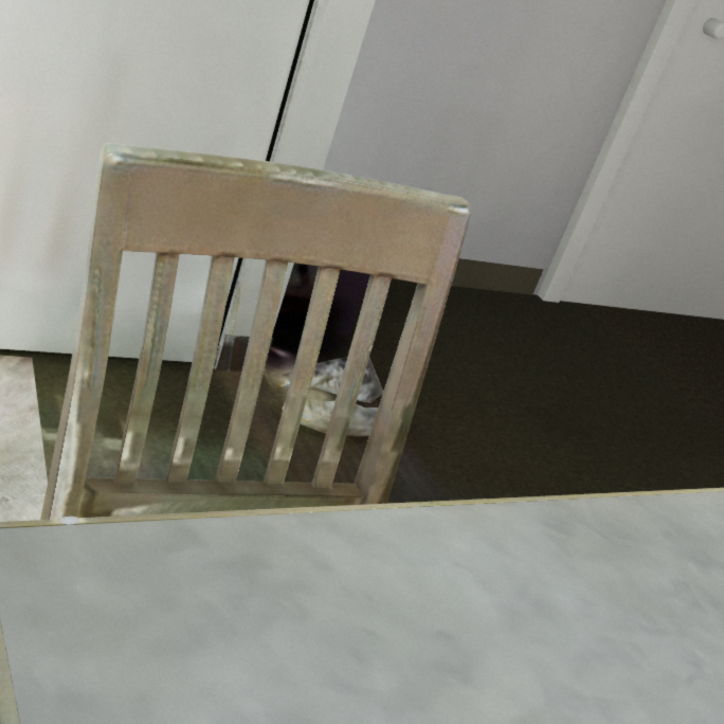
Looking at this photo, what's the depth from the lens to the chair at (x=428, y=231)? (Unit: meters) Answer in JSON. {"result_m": 1.121}
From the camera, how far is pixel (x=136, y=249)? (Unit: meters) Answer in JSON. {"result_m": 0.988}
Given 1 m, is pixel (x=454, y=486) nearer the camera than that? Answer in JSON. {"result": false}
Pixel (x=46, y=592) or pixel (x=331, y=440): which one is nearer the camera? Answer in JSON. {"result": "pixel (x=46, y=592)"}
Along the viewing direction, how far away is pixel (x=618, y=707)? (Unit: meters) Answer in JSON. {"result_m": 0.701}
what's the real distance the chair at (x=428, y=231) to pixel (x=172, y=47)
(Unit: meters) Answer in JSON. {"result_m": 1.044}
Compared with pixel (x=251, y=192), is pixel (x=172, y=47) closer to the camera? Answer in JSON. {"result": false}
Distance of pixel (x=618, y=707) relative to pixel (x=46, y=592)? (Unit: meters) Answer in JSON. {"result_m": 0.393}
